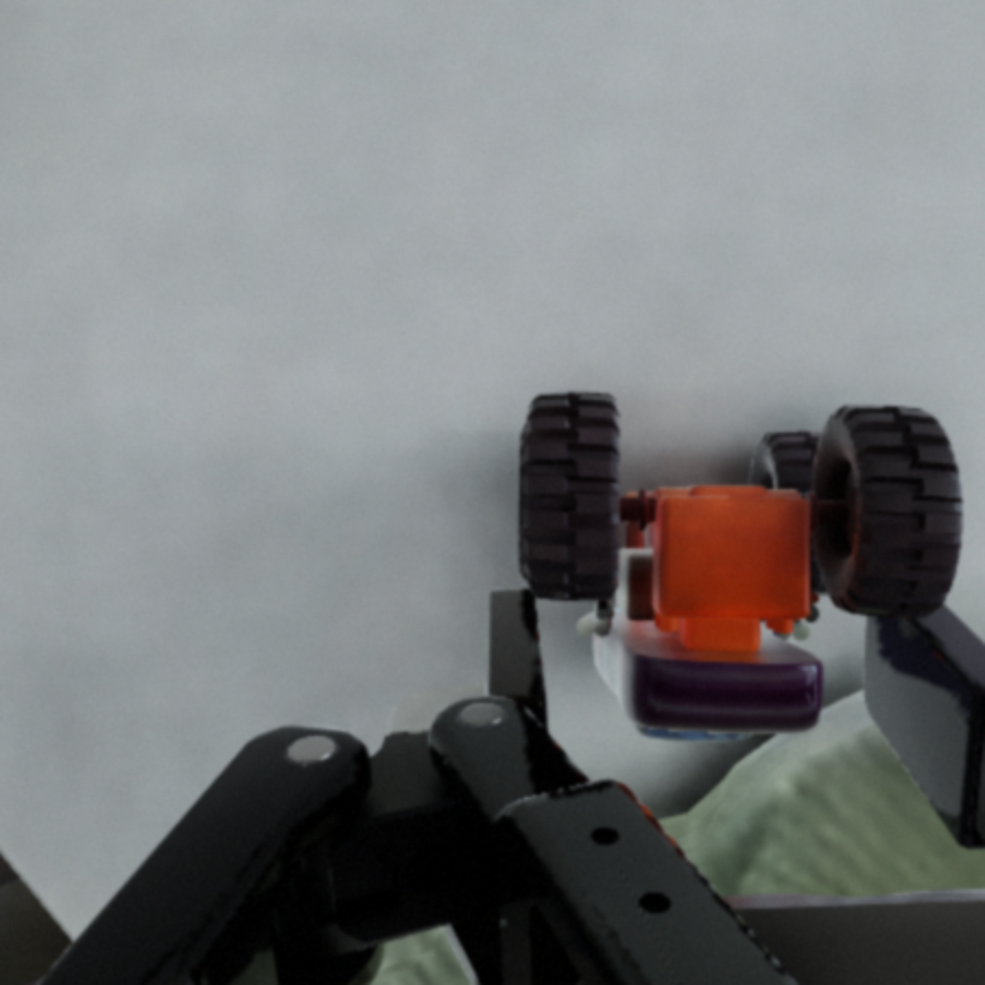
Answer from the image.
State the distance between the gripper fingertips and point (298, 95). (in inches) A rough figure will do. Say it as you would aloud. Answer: four inches
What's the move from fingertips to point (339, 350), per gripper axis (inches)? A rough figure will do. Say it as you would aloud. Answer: left: two inches / up: one inch / forward: one inch
